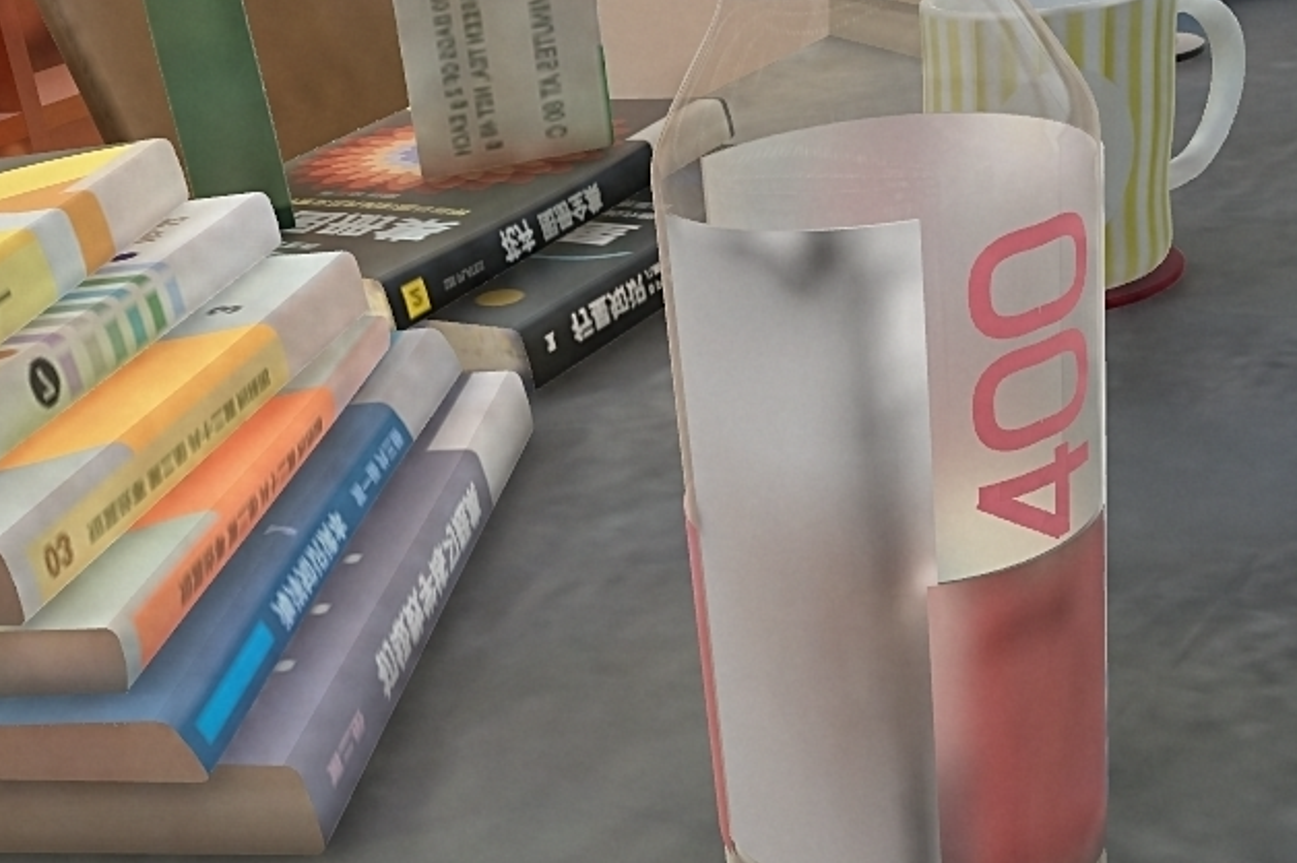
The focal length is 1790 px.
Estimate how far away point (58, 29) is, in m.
1.271
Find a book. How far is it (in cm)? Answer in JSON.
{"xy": [141, 574], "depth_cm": 39.1}
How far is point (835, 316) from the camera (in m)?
0.216
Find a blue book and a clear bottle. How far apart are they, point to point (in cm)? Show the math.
Blue book: pixel (341, 480), depth ≈ 47.1 cm
Clear bottle: pixel (845, 581), depth ≈ 23.2 cm
Gap across the image ≈ 7.9 cm
Depth gap = 47.1 - 23.2 = 23.9 cm
Straight-line distance = √(gap across the image² + depth gap²) = √(7.9² + 23.9²) = 25.2 cm
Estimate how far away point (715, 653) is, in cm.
25.7
